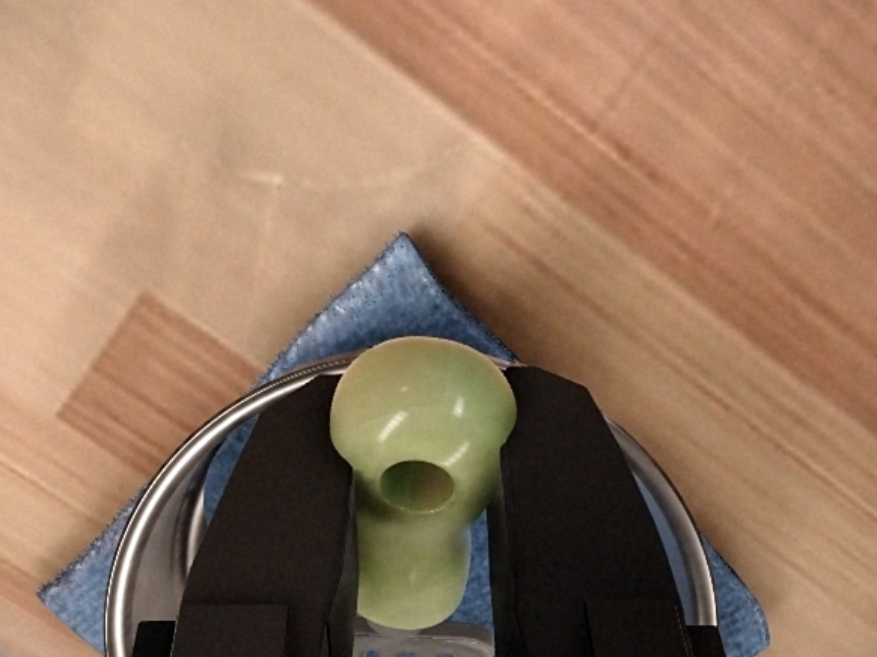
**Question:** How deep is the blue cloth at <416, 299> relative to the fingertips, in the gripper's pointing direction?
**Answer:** 4 centimeters forward.

